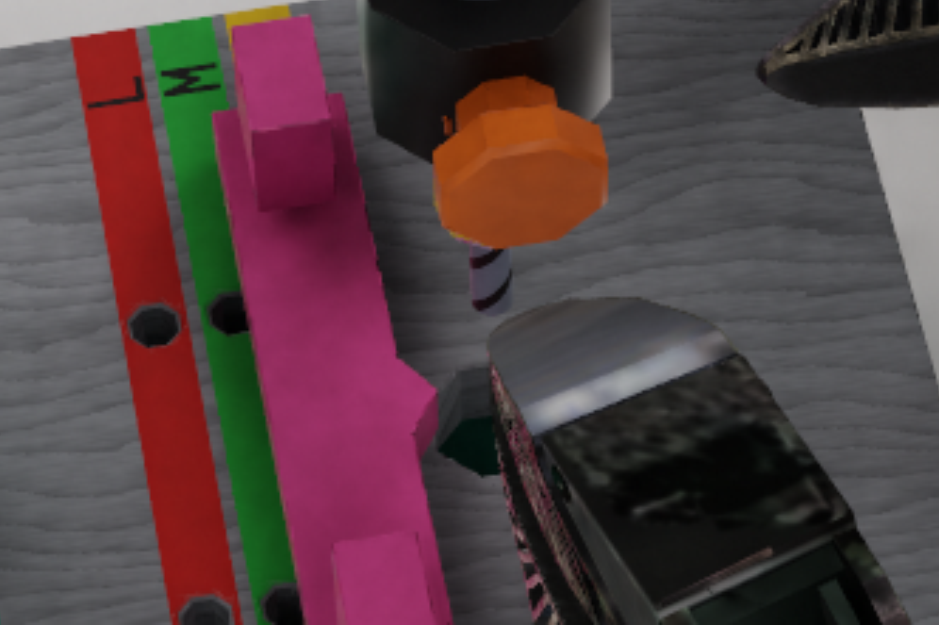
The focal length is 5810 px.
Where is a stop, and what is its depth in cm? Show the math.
Position in the image: (386, 564)
Edges: (252, 342), (389, 316)
Size in pixels = √((389 − 252)² + (342 − 316)²) = 139 px
True size ≈ 2.0 cm
Distance from the camera = focal length × true size ÷ size in pixels = 5810 × 2.0 ÷ 139 = 83.6 cm
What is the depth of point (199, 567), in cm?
83.5
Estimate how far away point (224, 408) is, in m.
0.852
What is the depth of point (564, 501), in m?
0.693
